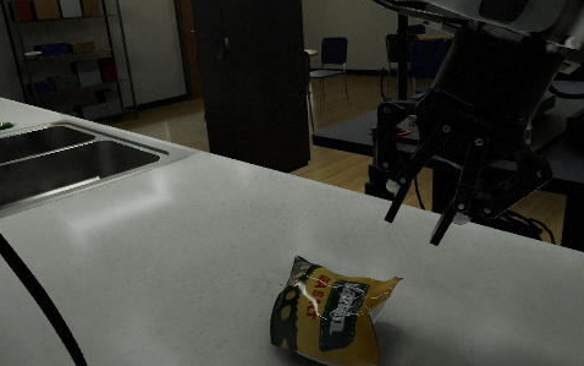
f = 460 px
Q: which of the black power cord at 20,265 and the spot at 158,212 does the camera see from farther away
A: the spot at 158,212
Q: Does the camera see the spot at 237,289 at a greater distance than the spot at 64,154?
A: no
Q: Depth estimate for the spot at 436,309, please.
A: 49.7 centimeters
Q: Which lies at the greater depth: the spot at 159,364 or the spot at 492,174?
A: the spot at 492,174
Q: Could you check if the spot at 264,218 is closer to the camera than 30 centimeters?
A: no
Q: Estimate, in the real 3D scene, the distance from the spot at 237,289 to the black power cord at 20,265.
A: 29.5 centimeters
Q: How much distance lies between the spot at 159,364 and the spot at 264,218, point to point?
A: 32.2 centimeters
Q: How far apart are the spot at 436,309 and the spot at 158,212 in real space, point to point?
A: 47.3 centimeters
